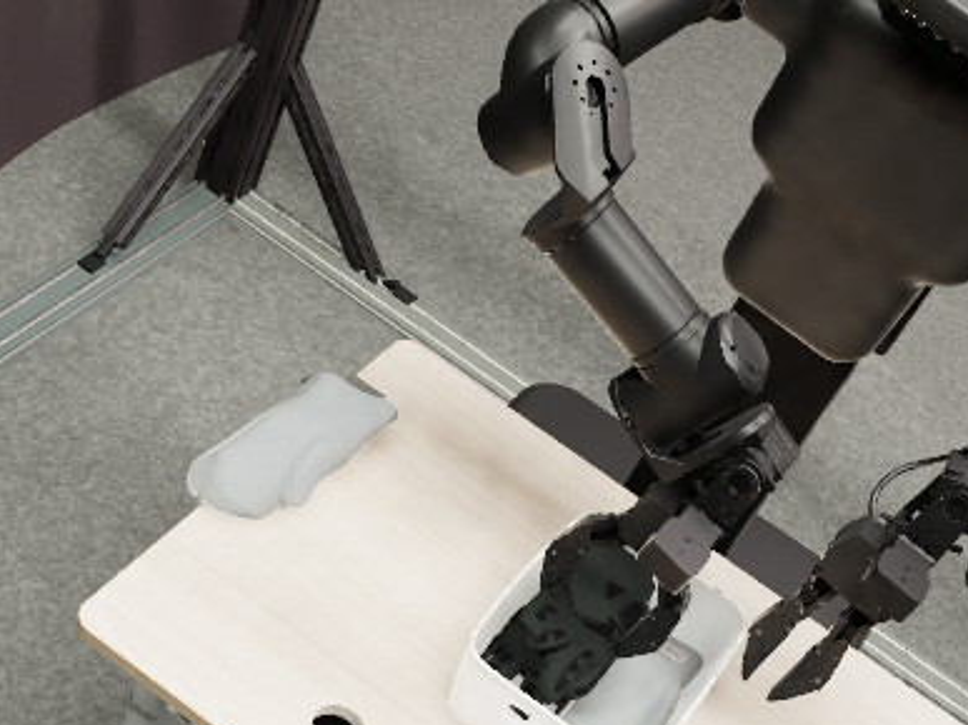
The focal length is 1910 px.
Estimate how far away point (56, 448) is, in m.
2.709
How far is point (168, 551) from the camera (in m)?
1.802
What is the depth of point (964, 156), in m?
1.663
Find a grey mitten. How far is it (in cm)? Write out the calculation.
Position in the image: (303, 448)
Endpoints: (265, 410), (319, 487)
Apparent span = sqrt((319 - 265)**2 + (487 - 410)**2) = 94 px
Real span ~ 9.5 cm
Distance from the camera = focal length * real span / apparent span = 1910 * 9.5 / 94 = 193.0 cm
